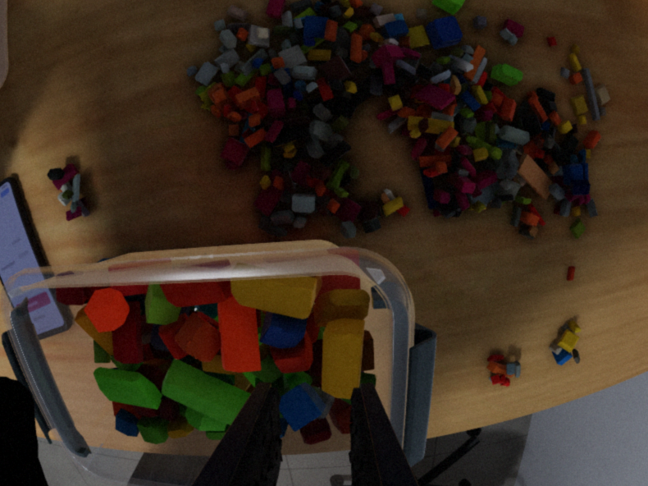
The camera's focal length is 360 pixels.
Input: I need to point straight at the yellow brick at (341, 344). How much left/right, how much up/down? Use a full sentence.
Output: To face the yellow brick at (341, 344) head-on, the hand should translate 1.0 cm right and 0.3 cm up.
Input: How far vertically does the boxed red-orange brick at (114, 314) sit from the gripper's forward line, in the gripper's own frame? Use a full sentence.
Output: The up/down offset of the boxed red-orange brick at (114, 314) from the tool axis, in the gripper's own frame, is 1.3 cm up.
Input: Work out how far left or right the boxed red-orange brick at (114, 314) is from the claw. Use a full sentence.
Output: I need to move sideways to line up with the boxed red-orange brick at (114, 314), and the move is 12.1 cm left.
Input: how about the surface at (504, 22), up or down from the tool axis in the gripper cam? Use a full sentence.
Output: To aim directly at the surface at (504, 22), the end effector must shift, in its own camera frame, up.
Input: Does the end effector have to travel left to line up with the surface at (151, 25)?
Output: Yes.
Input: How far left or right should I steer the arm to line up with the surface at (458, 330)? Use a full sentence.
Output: To line the gripper up with the surface at (458, 330), it needs to move 11.9 cm right.
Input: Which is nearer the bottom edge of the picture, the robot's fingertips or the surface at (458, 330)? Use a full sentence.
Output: The robot's fingertips are nearer the bottom of the picture than the surface at (458, 330).
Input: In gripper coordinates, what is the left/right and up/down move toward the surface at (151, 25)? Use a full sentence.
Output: The alignment correction needed for the surface at (151, 25) in the gripper frame is 14.2 cm left and 23.3 cm up.
